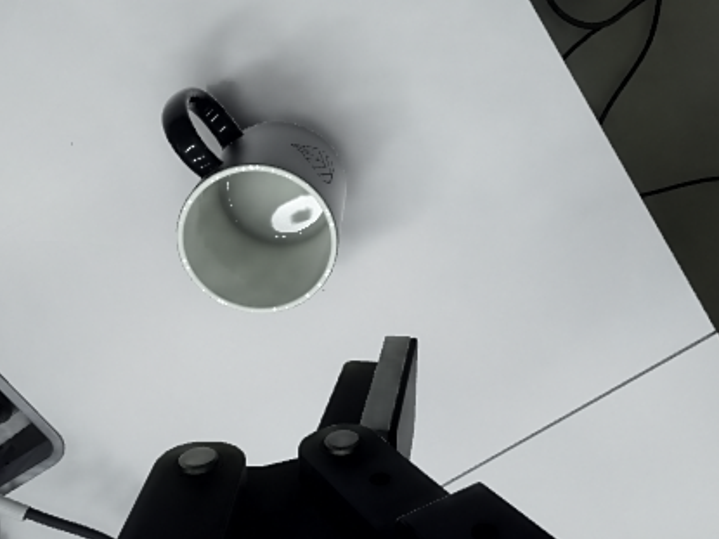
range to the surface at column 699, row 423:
56.2 cm
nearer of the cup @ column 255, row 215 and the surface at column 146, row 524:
The surface at column 146, row 524
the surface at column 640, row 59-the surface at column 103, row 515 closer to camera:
The surface at column 103, row 515
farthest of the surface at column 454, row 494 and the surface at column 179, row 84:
The surface at column 179, row 84
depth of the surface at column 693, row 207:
125.9 cm
